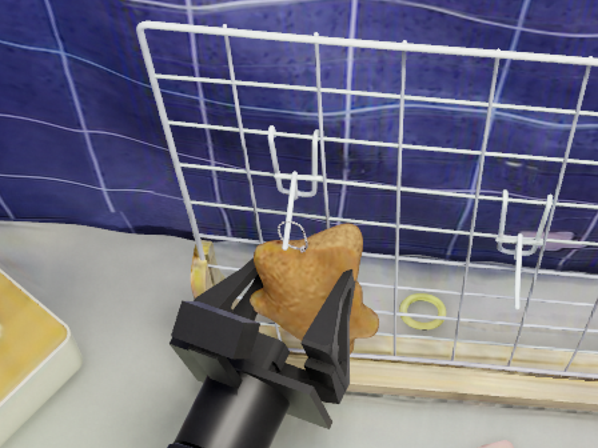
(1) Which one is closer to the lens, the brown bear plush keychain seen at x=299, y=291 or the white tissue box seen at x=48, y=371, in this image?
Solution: The brown bear plush keychain.
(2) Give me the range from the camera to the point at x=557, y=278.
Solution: ~110.7 cm.
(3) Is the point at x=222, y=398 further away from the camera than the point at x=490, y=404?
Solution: No.
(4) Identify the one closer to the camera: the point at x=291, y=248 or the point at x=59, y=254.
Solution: The point at x=291, y=248.
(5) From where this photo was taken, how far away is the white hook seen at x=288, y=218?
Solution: ~74.6 cm.
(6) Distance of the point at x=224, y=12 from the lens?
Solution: ~74.6 cm.
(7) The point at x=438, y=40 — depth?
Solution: ~77.7 cm.
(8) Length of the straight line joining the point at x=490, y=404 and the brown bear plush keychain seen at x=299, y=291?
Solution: ~33.3 cm.
